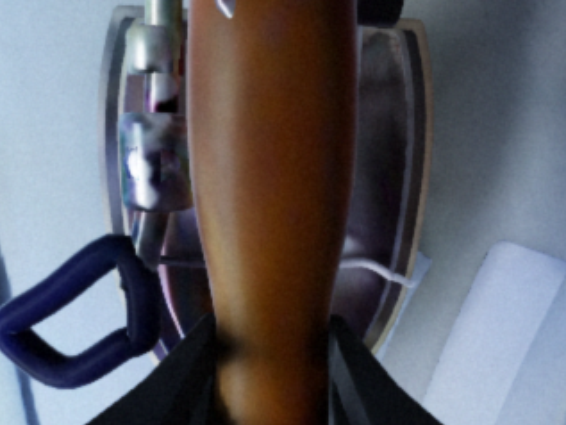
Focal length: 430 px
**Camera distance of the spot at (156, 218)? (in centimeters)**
~12.6 cm

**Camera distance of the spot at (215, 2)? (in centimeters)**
~7.1 cm

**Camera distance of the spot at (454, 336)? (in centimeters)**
~24.8 cm

